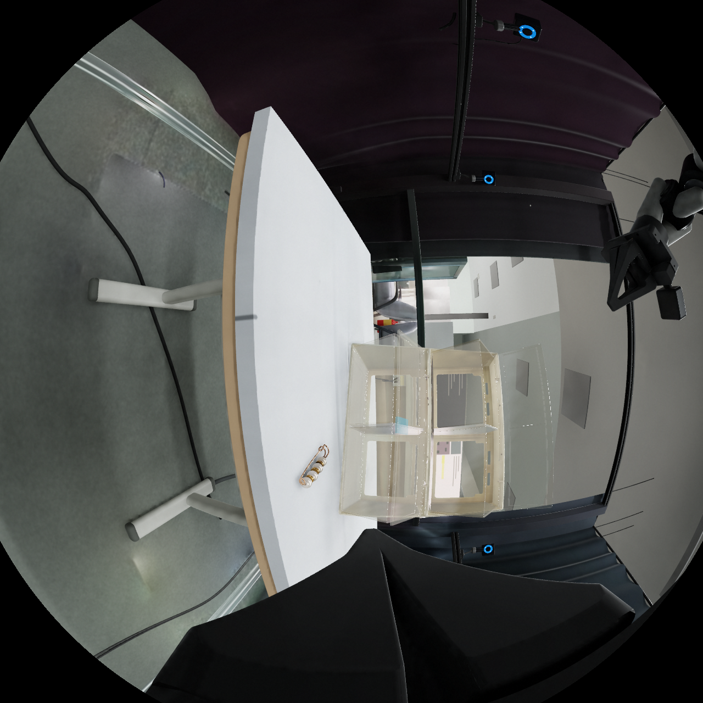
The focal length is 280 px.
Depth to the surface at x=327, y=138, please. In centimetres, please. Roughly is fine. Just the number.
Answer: 115
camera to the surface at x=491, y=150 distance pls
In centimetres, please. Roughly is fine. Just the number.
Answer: 116
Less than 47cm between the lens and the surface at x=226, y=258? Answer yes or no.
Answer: Yes.
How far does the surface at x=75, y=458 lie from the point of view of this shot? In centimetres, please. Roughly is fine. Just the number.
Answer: 41
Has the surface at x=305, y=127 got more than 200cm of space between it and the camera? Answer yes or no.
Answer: No.
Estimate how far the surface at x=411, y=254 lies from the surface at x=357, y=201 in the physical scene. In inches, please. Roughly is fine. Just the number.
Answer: 18
